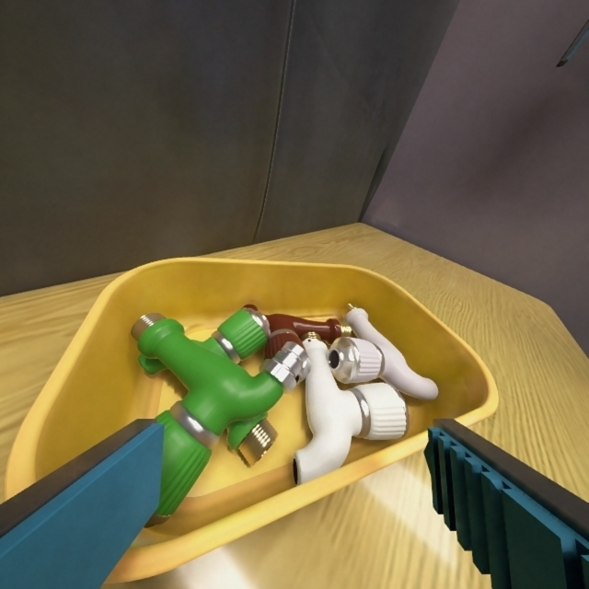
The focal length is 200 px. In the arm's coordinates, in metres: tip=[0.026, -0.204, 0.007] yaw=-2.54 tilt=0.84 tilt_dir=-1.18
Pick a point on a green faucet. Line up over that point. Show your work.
Green faucet: pixel (212, 394)
Where the gripper would land: (260, 505)
Error right in the image ≈ -0.033 m
Error up in the image ≈ 0.033 m
Image right, in the arm's axes = (cos(yaw), sin(yaw)) = (cos(-2.54), sin(-2.54)) = (-0.824, -0.566)
Image up, in the arm's axes = (-sin(yaw), cos(yaw)) = (0.566, -0.824)
Move = error right × image right + error up × image up = -0.033 × (-0.824, -0.566) + 0.033 × (0.566, -0.824) = (0.046, -0.009) m
Target = tip + move = (0.026, -0.204) + (0.046, -0.009) = (0.072, -0.213) m
Length of the move = √(0.046² + (-0.009)²) = 0.047 m
Already lined up (within 0.02 m)? 0.047 ≥ 0.02, so no
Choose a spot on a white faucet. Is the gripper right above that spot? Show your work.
White faucet: pixel (363, 407)
Where the gripper would land: (260, 505)
Error right in the image ≈ 0.057 m
Error up in the image ≈ 0.042 m
Image right, in the arm's axes = (cos(yaw), sin(yaw)) = (cos(-2.54), sin(-2.54)) = (-0.824, -0.566)
Image up, in the arm's axes = (-sin(yaw), cos(yaw)) = (0.566, -0.824)
Move = error right × image right + error up × image up = 0.057 × (-0.824, -0.566) + 0.042 × (0.566, -0.824) = (-0.023, -0.067) m
Target = tip + move = (0.026, -0.204) + (-0.023, -0.067) = (0.003, -0.271) m
Length of the move = √((-0.023)² + (-0.067)²) = 0.071 m
Lined up (within 0.02 m)? 0.071 ≥ 0.02, so no
